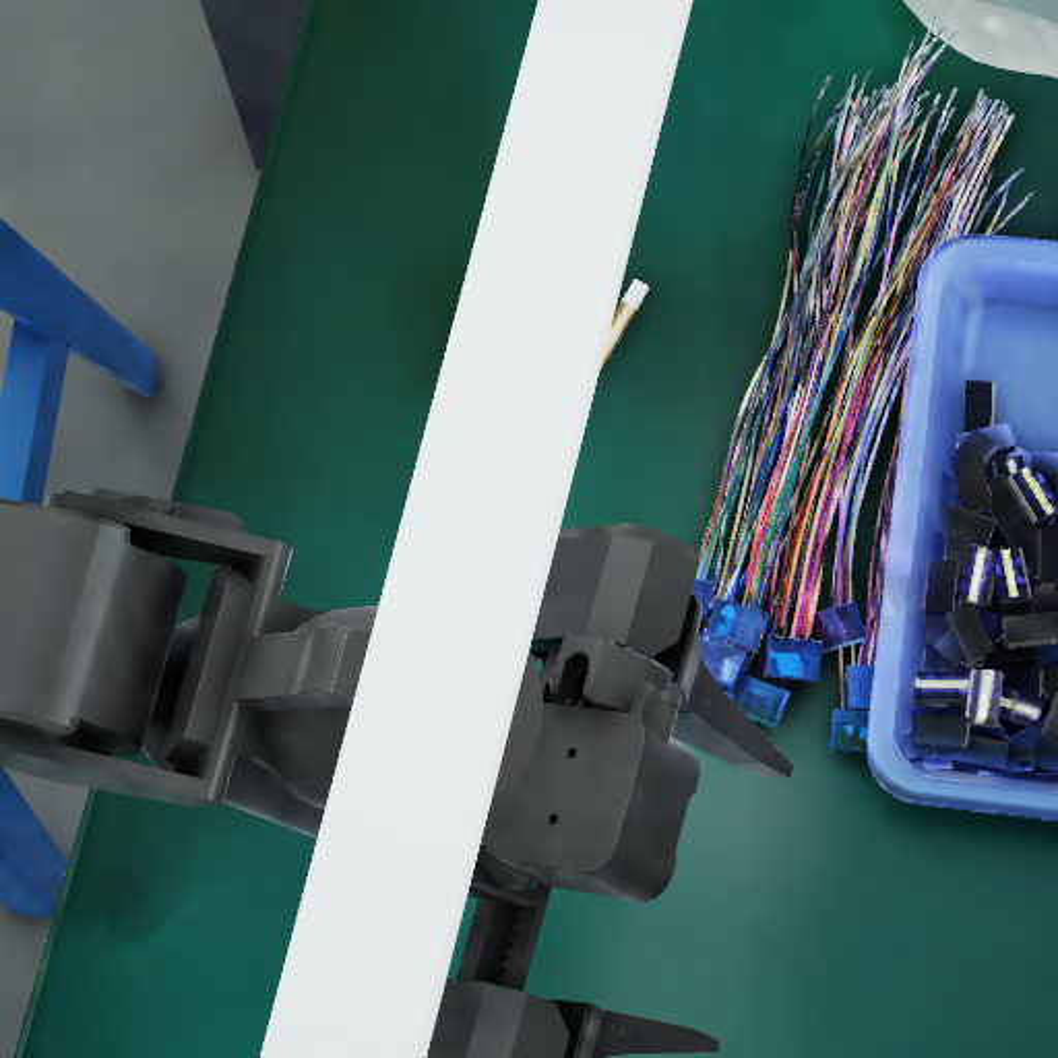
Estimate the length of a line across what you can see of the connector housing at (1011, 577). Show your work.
True span ≈ 2.3 cm
Opposite edges: (1005, 547), (1016, 602)
Apparent span = √((1016 - 1005)² + (602 - 547)²) = 56 px
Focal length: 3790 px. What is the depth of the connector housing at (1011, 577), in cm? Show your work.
Distance = focal length × true span / apparent span = 3790 × 2.3 / 56 = 155.7 cm
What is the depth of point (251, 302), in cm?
156.3
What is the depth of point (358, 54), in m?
1.590
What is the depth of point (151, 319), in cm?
235.4
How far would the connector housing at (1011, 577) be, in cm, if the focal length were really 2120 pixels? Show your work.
Distance = focal length × true span / apparent span = 2120 × 2.3 / 56 = 87.1 cm
